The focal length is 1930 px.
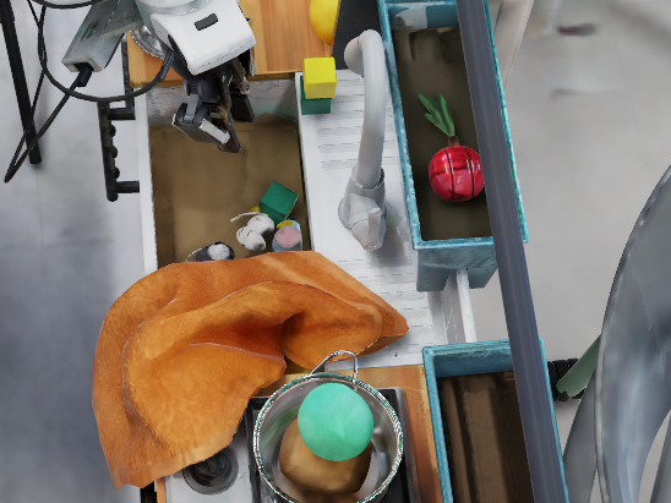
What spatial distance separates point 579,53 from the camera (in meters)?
2.640

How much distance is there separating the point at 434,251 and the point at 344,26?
29.4 centimetres

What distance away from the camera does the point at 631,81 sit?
262.4 centimetres

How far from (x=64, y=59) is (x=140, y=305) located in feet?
0.793

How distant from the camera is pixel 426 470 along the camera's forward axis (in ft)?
5.705

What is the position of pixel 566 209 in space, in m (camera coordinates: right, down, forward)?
(0.302, -0.054, 2.527)

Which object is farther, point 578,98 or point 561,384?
point 578,98

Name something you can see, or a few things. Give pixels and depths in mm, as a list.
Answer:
- green ball (336, 419): 1579 mm
- orange towel (183, 316): 1752 mm
- red striped vegetable (445, 167): 1695 mm

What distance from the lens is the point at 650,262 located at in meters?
1.656

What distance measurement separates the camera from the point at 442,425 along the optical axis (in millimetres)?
1636

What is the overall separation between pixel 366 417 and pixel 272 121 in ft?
1.648

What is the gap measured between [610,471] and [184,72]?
0.535 metres

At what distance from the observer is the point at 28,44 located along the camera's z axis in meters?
2.594

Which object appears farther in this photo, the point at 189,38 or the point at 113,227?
the point at 113,227

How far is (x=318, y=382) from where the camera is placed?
167.8 cm

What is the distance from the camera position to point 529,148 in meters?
2.566

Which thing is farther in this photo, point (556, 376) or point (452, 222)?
point (556, 376)

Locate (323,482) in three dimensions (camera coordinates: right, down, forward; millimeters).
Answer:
(-10, 197, 1639)
